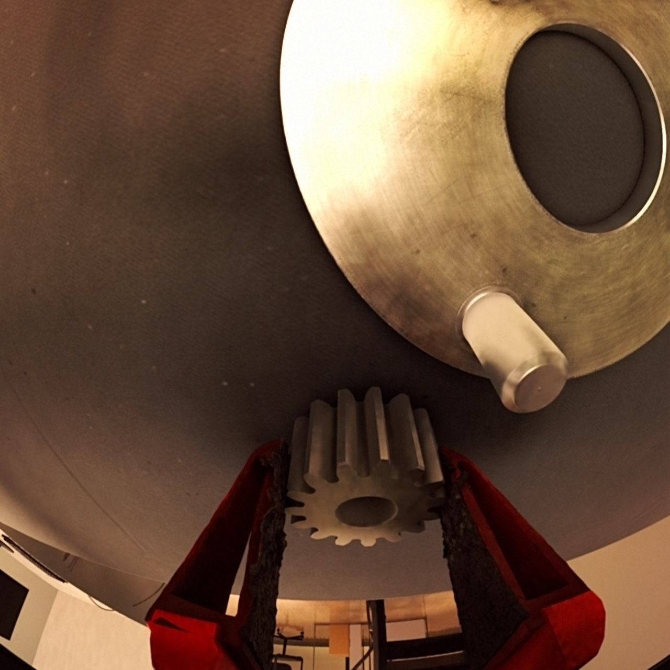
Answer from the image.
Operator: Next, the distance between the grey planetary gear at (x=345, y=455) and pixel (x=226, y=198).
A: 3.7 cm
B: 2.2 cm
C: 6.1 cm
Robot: C
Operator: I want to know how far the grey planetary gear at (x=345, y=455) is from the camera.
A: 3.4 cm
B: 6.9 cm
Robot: B
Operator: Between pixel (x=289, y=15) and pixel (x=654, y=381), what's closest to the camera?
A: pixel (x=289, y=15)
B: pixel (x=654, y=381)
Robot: A
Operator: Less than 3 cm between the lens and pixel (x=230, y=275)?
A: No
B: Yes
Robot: A
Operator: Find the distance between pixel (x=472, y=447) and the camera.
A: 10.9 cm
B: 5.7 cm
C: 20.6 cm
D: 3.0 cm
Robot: A
